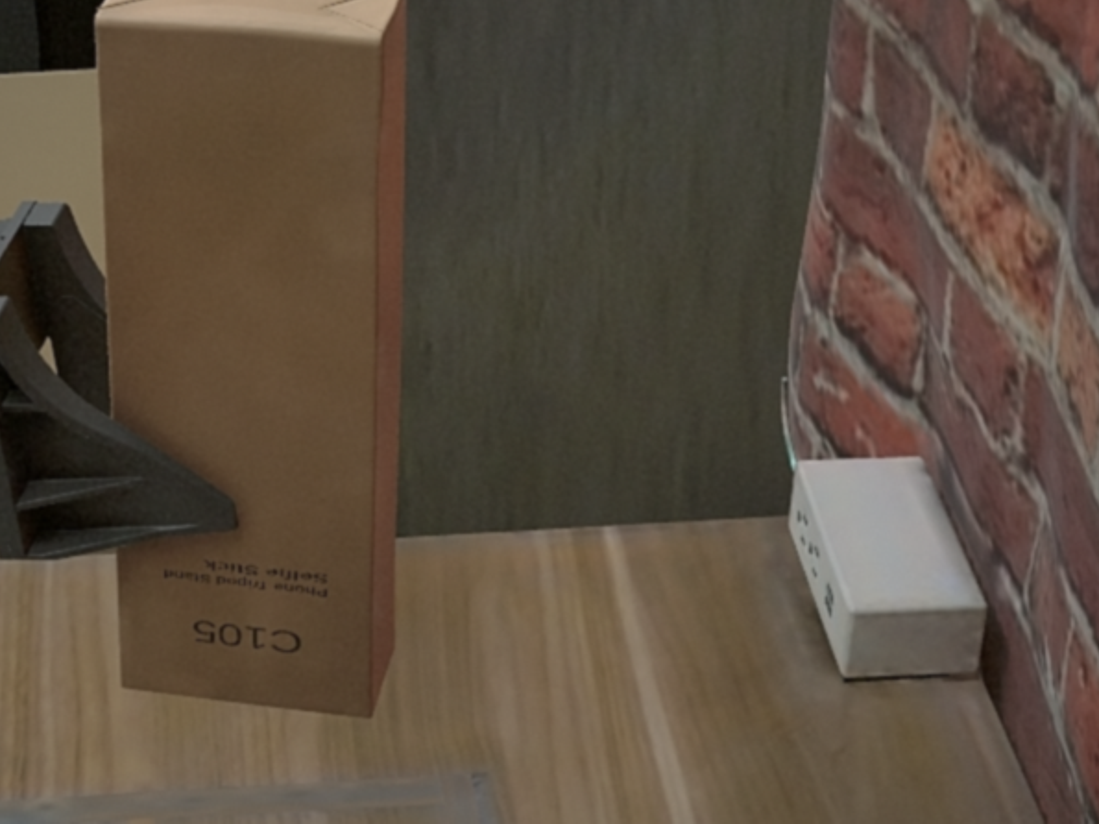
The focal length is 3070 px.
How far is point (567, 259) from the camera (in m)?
2.942
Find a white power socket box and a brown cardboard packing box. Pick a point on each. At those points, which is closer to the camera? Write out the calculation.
White power socket box: at (881, 586), depth ~ 156.1 cm
Brown cardboard packing box: at (292, 263), depth ~ 105.9 cm
Comparison: 105.9 < 156.1
Closer to the camera: brown cardboard packing box
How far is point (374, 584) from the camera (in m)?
1.125
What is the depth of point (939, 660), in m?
1.565
